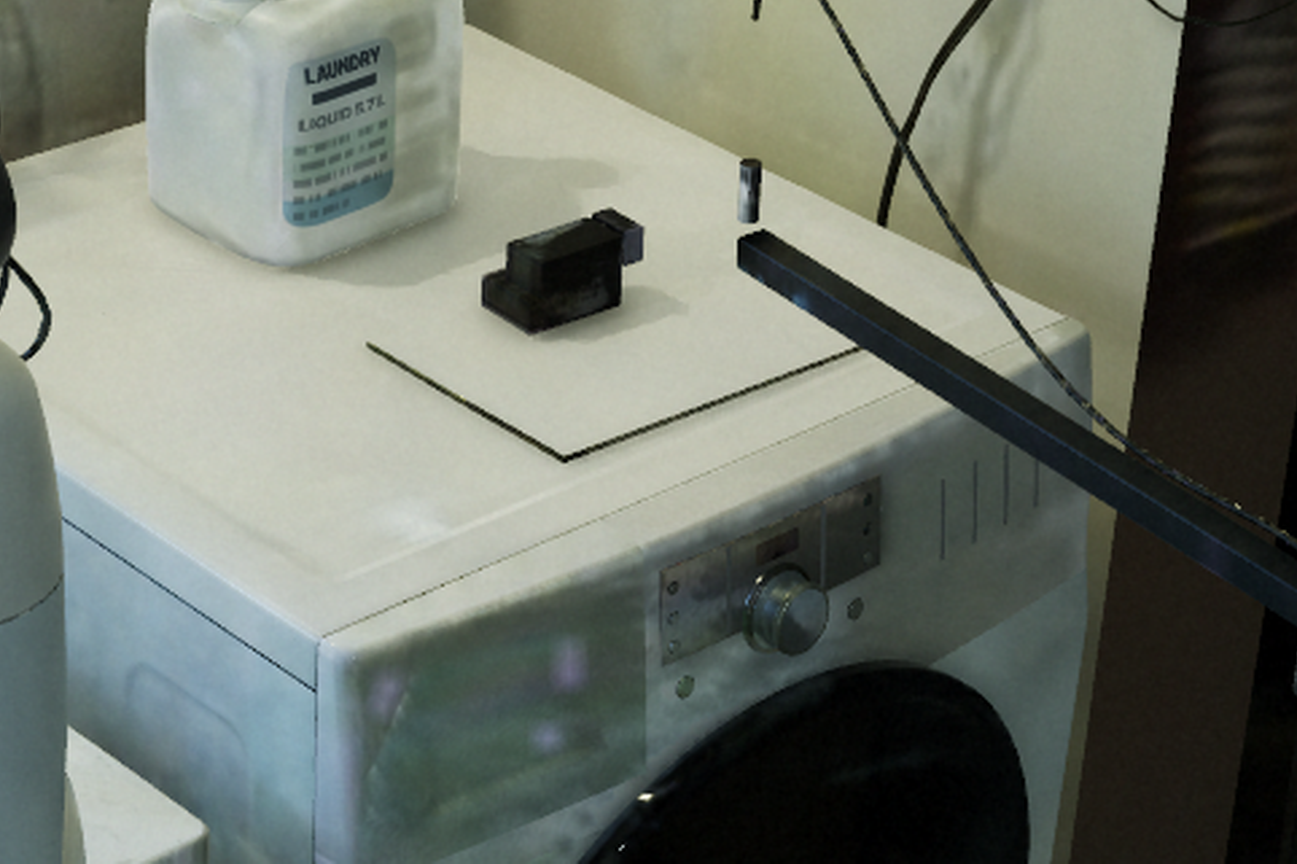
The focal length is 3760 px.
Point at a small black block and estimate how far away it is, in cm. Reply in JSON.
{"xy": [563, 267], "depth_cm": 257.3}
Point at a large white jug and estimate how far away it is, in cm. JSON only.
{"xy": [340, 149], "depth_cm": 262.5}
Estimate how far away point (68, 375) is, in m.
2.48
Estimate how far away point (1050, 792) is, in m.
2.77
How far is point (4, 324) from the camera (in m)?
2.54
